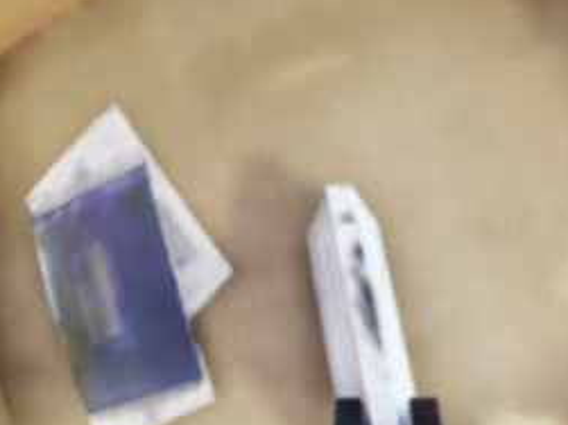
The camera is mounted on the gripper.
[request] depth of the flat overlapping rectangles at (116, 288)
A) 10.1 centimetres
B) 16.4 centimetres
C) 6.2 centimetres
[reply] B
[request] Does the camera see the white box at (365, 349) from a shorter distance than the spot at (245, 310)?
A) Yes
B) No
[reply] A
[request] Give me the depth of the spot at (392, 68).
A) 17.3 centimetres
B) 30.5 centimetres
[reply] A
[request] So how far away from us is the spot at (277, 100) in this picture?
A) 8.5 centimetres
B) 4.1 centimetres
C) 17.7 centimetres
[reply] C
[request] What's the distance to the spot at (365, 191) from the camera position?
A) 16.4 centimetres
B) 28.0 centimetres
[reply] A
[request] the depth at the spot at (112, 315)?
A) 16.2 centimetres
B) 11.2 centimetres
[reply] A
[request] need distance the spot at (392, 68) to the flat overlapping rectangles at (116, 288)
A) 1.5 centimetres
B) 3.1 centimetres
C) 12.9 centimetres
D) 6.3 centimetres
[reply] C
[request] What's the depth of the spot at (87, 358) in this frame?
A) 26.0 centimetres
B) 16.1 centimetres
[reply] B
